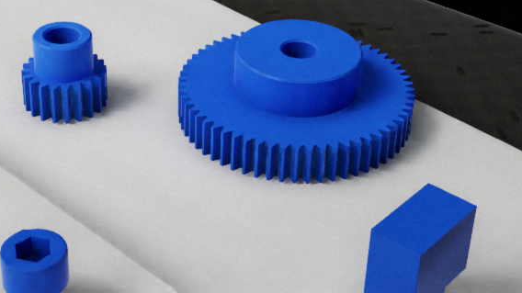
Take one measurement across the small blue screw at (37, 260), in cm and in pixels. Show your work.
Real size ≈ 1.2 cm
Opposite edges: (0, 260), (68, 260)
Size in the image = 68 − 0 = 68 px
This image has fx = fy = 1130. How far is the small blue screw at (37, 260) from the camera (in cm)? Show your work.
Distance = focal length × real size ÷ size in the image = 1130 × 1.2 ÷ 68 = 19.9 cm
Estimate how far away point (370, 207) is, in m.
0.272
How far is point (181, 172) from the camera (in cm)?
28.0
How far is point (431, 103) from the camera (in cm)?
32.3
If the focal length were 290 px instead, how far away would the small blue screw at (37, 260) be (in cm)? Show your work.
Distance = focal length × real size ÷ size in the image = 290 × 1.2 ÷ 68 = 5.1 cm
